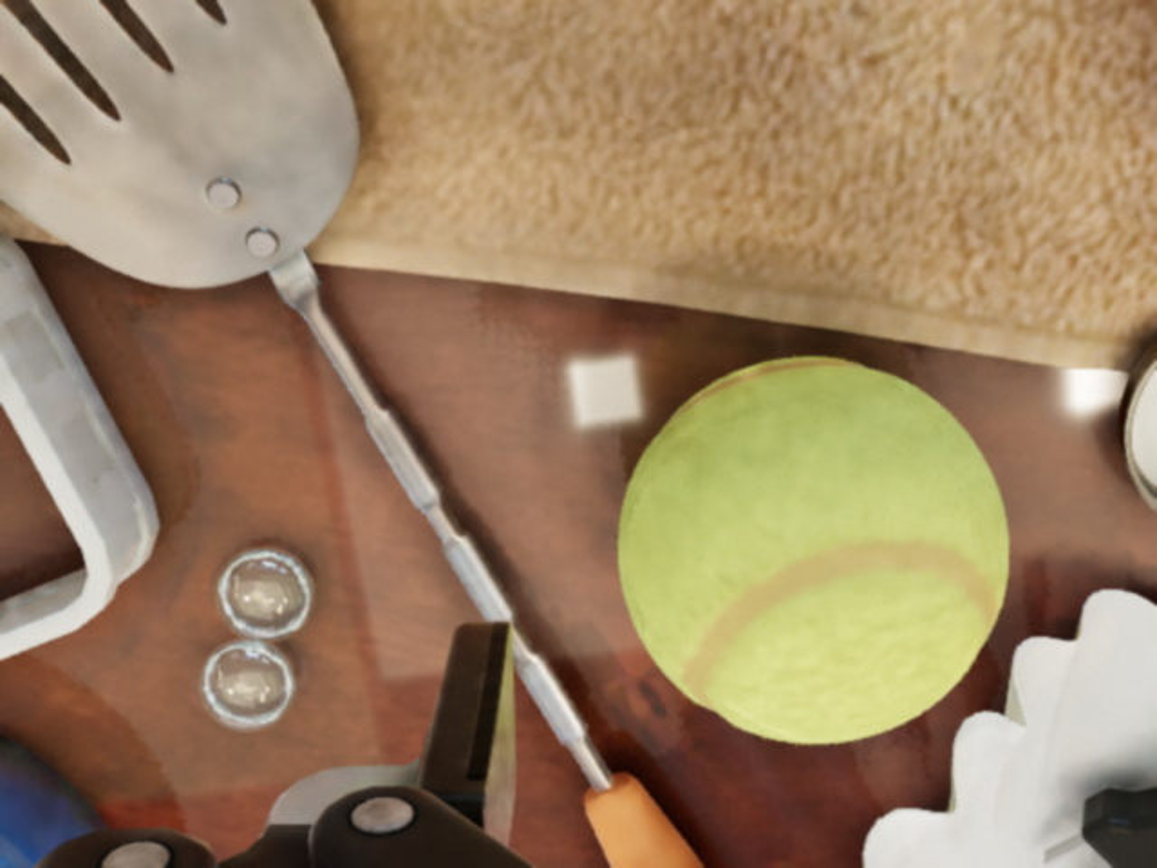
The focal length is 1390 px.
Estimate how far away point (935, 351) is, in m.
0.256
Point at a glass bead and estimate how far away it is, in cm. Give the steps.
Pixel: (250, 695)
Edges: (198, 685), (296, 685)
Apparent size = 296 - 198 = 98 px
Actual size: about 1.9 cm
Distance from the camera = focal length * actual size / apparent size = 1390 * 1.9 / 98 = 26.9 cm
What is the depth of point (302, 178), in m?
0.239
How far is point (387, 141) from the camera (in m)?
0.241
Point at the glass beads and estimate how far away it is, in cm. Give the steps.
Pixel: (255, 588)
Edges: (215, 594), (314, 594)
Apparent size = 314 - 215 = 99 px
Actual size: about 1.8 cm
Distance from the camera = focal length * actual size / apparent size = 1390 * 1.8 / 99 = 25.3 cm
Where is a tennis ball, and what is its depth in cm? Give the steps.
Pixel: (807, 583)
Edges: (627, 488), (999, 612)
Apparent size = sqrt((999 - 627)^2 + (612 - 488)^2) = 392 px
Actual size: about 6.1 cm
Distance from the camera = focal length * actual size / apparent size = 1390 * 6.1 / 392 = 21.6 cm
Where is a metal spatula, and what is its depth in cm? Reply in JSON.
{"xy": [257, 172], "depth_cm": 23.8}
